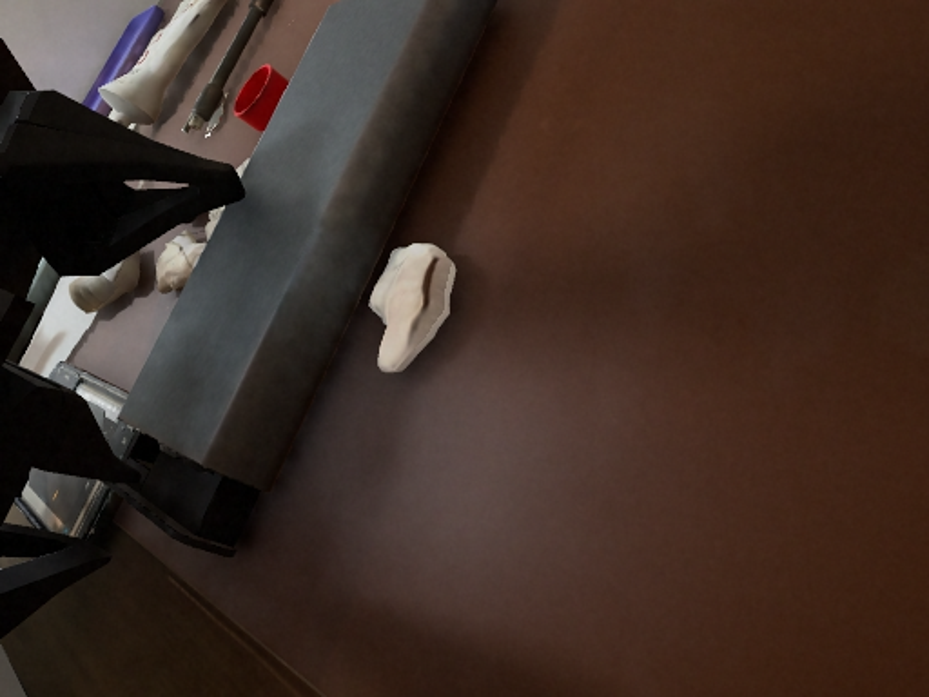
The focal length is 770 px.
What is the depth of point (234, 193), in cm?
30.6
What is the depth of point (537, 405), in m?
0.194
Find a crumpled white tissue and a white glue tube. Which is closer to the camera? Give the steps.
Crumpled white tissue: pixel (416, 289), depth ≈ 23.3 cm
White glue tube: pixel (155, 66), depth ≈ 53.9 cm
Compare the depths: 23.3 < 53.9
Closer to the camera: crumpled white tissue
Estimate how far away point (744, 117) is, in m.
0.189
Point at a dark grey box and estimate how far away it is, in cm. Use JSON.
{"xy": [278, 264], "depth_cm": 26.3}
